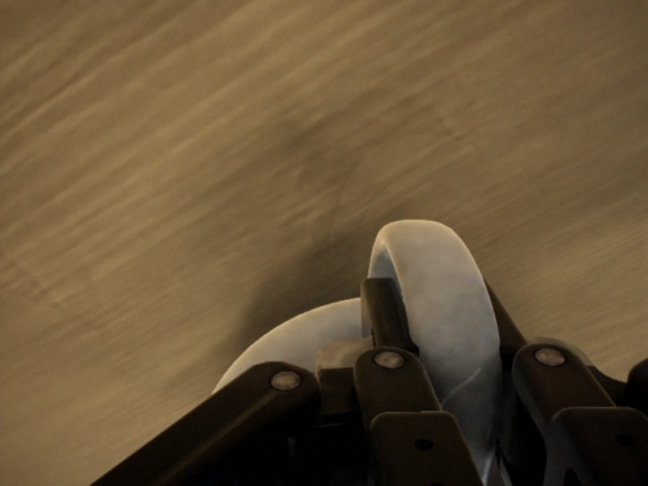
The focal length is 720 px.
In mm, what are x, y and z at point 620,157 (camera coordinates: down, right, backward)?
(-25, 87, -213)

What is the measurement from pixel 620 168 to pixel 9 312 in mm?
199

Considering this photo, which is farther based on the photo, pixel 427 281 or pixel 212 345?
pixel 212 345

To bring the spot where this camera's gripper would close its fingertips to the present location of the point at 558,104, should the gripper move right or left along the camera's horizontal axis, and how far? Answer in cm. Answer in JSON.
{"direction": "right", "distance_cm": 4.2}

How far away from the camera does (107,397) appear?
0.27 m

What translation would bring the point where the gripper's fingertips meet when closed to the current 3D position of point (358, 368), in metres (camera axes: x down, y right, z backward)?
(0.004, -0.017, 0.049)

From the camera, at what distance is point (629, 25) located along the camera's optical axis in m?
0.19

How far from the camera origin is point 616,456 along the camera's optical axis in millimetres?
93

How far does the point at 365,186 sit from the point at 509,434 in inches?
3.95

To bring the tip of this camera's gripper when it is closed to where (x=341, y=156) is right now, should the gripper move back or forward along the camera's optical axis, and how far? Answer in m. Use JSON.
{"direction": "forward", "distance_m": 0.036}

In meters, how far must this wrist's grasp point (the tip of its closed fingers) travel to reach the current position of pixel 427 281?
0.03

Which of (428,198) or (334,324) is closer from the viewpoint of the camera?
(334,324)

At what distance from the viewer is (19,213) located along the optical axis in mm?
212

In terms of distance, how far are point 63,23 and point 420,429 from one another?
136mm

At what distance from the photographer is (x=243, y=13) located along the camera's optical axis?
0.18 meters

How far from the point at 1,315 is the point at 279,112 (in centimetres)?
12.0

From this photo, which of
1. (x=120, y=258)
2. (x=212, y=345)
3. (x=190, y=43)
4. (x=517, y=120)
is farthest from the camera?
(x=212, y=345)

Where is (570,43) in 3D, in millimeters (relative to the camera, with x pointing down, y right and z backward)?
(-52, 64, -188)

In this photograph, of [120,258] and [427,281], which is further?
[120,258]

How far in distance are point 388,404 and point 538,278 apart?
147mm

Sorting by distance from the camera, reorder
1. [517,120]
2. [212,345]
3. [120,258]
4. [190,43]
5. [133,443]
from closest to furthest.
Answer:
[190,43] < [517,120] < [120,258] < [212,345] < [133,443]

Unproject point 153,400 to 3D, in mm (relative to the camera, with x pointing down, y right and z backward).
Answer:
(59, -64, -272)

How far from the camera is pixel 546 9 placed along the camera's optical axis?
0.596 ft

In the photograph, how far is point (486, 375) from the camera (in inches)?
5.18

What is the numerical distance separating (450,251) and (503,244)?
0.09 meters

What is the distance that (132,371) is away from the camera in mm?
261

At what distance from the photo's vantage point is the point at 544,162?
8.35 inches
